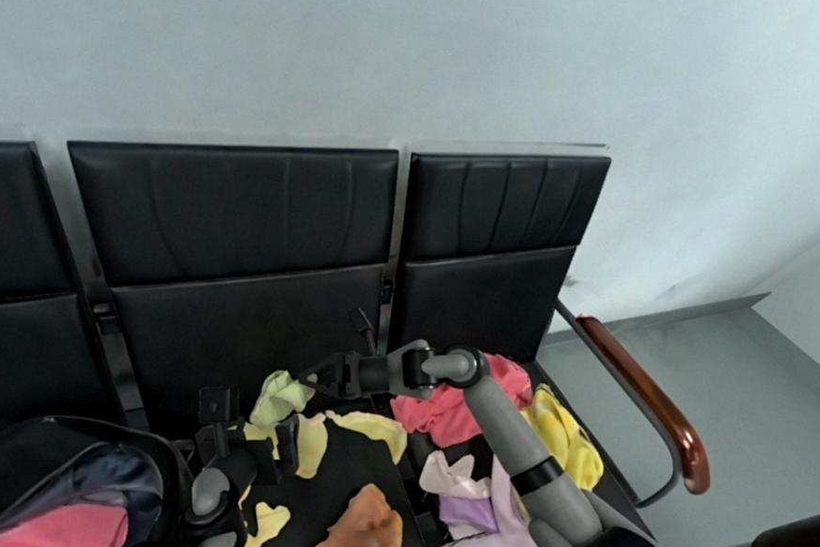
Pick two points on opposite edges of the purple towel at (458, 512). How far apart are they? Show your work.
Real size ≈ 11.0 cm
Edge pixels: (439, 511), (494, 515)
Size in the image = √((494 - 439)² + (515 - 511)²) = 55 px
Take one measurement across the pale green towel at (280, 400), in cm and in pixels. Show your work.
Real size ≈ 9.3 cm
Edge pixels: (262, 430), (293, 380)
Size in the image = √((293 - 262)² + (430 - 380)²) = 59 px
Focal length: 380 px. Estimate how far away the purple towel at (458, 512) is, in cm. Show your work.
Depth = focal length × real size / size in the image = 380 × 11.0 / 55 = 76.0 cm
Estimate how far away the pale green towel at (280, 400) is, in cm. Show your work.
Depth = focal length × real size / size in the image = 380 × 9.3 / 59 = 59.9 cm
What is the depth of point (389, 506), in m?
0.775
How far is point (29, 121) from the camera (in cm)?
51.0
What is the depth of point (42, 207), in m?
0.512
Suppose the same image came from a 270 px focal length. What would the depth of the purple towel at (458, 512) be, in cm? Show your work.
Depth = focal length × real size / size in the image = 270 × 11.0 / 55 = 54.0 cm
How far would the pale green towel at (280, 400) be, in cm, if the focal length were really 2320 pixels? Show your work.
Depth = focal length × real size / size in the image = 2320 × 9.3 / 59 = 365.7 cm
